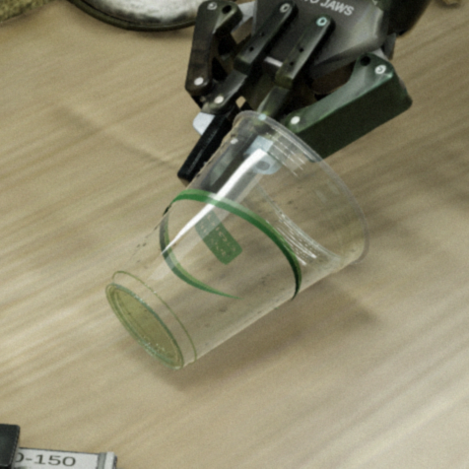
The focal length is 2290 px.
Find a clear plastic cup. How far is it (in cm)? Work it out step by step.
Pixel: (210, 267)
Endpoints: (141, 346), (325, 162)
Span in pixels = sqrt((325 - 141)^2 + (346 - 162)^2) = 260 px
Physical span ≈ 12.5 cm
Depth = focal length * physical span / span in pixels = 2290 * 12.5 / 260 = 110.1 cm
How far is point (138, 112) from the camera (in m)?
1.283
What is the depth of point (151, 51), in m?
1.342
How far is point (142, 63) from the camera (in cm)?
133.0
